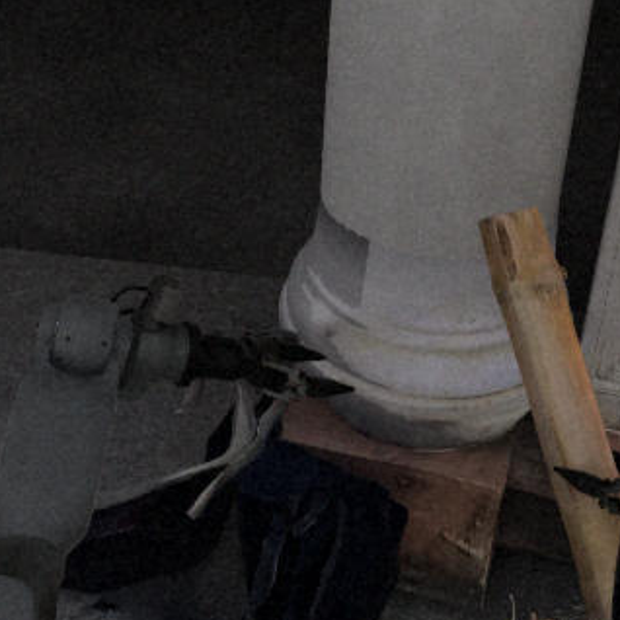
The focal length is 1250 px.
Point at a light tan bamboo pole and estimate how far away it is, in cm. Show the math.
Pixel: (525, 250)
Edge pixels: (536, 429), (600, 410)
Span in pixels = sqrt((600 - 536)**2 + (429 - 410)**2) = 67 px
Actual span ~ 7.8 cm
Distance = focal length * actual span / span in pixels = 1250 * 7.8 / 67 = 145.5 cm
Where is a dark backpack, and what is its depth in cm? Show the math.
Pixel: (344, 529)
Edge pixels: (237, 526), (405, 526)
Span in pixels = 405 - 237 = 168 px
Actual span ~ 25.4 cm
Distance = focal length * actual span / span in pixels = 1250 * 25.4 / 168 = 189.0 cm
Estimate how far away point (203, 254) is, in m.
2.908
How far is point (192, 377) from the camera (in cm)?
134.6
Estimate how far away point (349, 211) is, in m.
1.825
